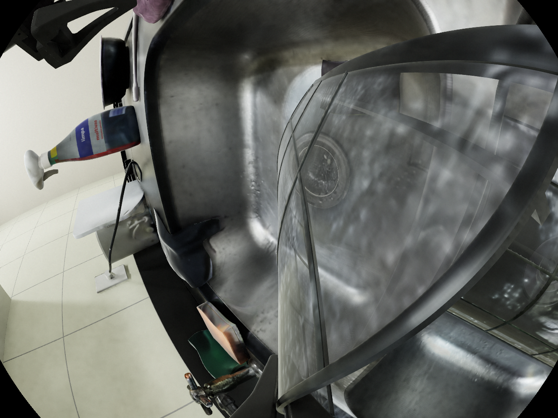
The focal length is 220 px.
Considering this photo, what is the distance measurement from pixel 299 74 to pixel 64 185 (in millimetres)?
1777

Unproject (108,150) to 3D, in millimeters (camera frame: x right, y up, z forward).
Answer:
(-315, 109, 309)

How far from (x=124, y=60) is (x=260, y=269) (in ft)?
1.66

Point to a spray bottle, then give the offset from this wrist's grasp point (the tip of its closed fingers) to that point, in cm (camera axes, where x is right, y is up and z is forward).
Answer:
[116,135], offset (-30.0, 21.1, 22.0)

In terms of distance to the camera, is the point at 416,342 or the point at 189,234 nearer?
the point at 416,342

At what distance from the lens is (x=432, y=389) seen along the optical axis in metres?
0.17

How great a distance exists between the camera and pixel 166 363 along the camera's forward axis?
32.4 cm

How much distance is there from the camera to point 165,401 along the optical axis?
0.825ft

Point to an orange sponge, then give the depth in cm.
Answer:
[229, 339], 25.0 cm

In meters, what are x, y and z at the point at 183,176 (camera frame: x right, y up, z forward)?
(-0.164, 0.056, 0.347)

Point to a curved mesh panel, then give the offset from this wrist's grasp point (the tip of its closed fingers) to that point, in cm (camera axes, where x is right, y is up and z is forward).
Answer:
(461, 148), offset (2.3, 8.3, -6.9)

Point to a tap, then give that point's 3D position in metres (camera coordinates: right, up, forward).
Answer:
(255,370), at (-0.035, -0.241, 0.263)

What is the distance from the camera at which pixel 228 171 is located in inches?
15.90

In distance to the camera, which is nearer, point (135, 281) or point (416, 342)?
point (416, 342)

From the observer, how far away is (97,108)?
1052 millimetres

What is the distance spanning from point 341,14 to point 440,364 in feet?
1.46

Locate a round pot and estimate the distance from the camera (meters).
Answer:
(113, 85), 0.295 meters

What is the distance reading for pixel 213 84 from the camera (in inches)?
12.22

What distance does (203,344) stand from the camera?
338mm

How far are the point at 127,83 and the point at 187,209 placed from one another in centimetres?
31.8

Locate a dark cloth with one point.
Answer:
[178,250]

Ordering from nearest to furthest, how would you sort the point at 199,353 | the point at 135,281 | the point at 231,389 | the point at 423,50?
the point at 423,50, the point at 231,389, the point at 199,353, the point at 135,281

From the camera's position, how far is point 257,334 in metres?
0.29
